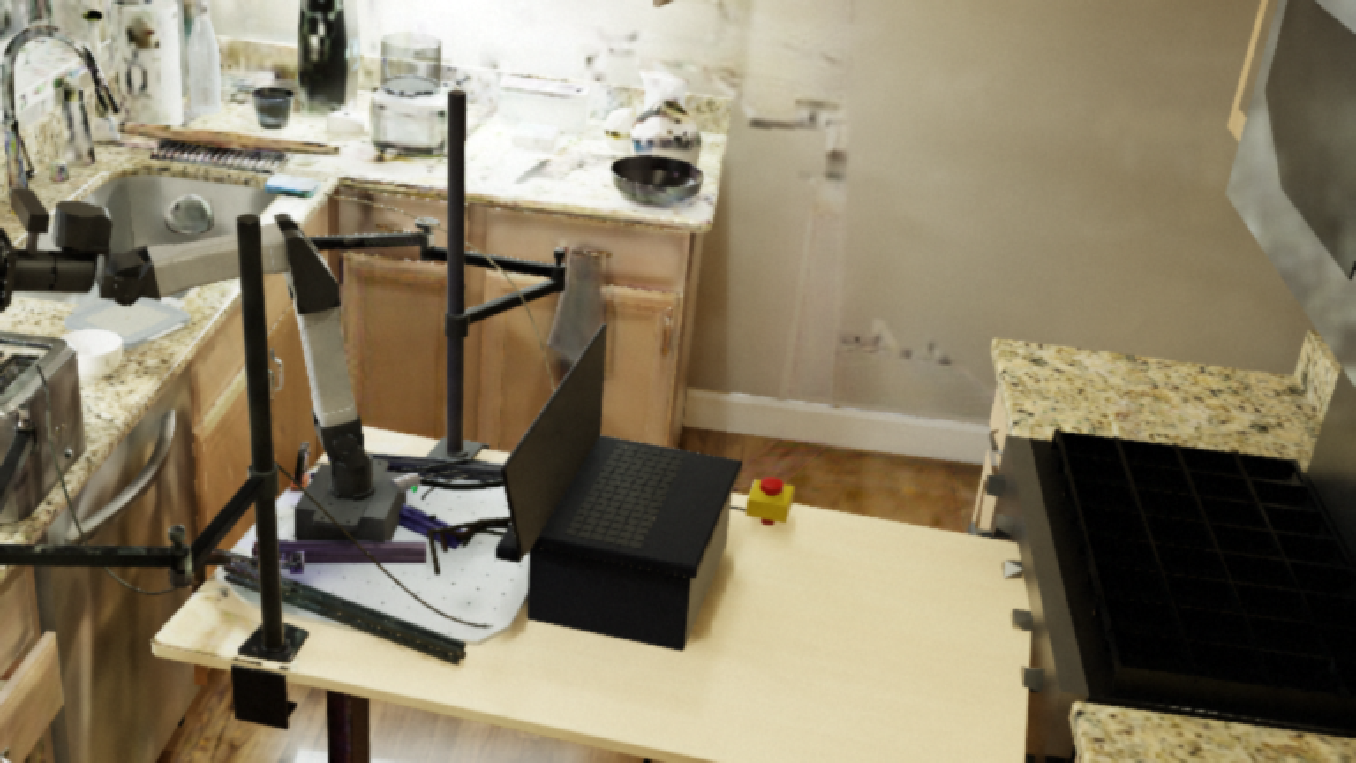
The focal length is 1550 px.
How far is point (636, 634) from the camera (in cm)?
225.8
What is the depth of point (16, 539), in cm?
222.6
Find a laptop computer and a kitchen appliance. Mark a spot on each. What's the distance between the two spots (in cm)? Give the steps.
Laptop computer: at (618, 504), depth ≈ 230.4 cm
Kitchen appliance: at (394, 108), depth ≈ 375.8 cm
Difference in the image plane ≈ 103.5 cm
Depth difference = 375.8 − 230.4 = 145.4 cm
Distance = √(difference in the image plane² + depth difference²) = √(103.5² + 145.4²) = 178.5 cm
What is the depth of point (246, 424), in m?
3.288
